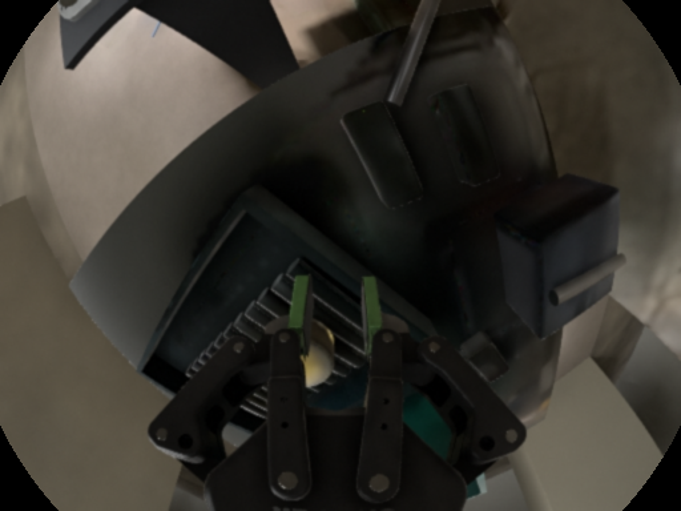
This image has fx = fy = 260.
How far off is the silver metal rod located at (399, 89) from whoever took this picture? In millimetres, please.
156 millimetres
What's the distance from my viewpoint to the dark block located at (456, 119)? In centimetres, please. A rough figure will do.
15 centimetres
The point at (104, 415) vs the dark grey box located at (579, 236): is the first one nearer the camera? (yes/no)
no
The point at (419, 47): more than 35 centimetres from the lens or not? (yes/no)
no
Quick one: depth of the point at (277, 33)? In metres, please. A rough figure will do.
0.32 metres
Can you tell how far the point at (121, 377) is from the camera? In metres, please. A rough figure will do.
1.16 metres
